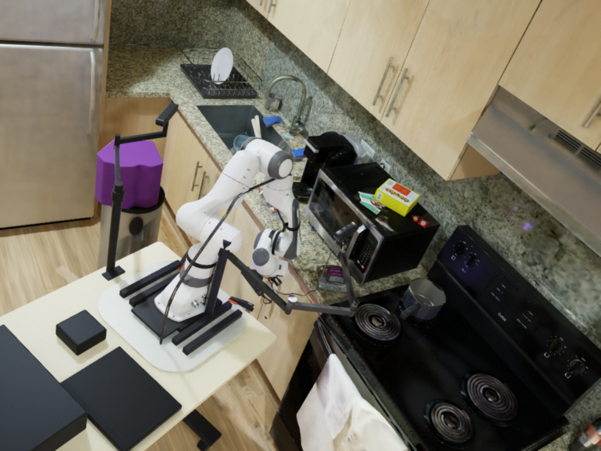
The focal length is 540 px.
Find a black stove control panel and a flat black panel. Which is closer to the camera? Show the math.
Black stove control panel: pixel (460, 269), depth ≈ 220.7 cm
Flat black panel: pixel (116, 390), depth ≈ 171.0 cm
Compare the depths: 171.0 < 220.7
Answer: flat black panel
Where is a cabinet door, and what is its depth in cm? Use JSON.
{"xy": [361, 37], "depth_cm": 221.7}
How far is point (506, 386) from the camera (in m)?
1.979
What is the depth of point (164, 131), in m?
2.240
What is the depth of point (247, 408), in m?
2.693
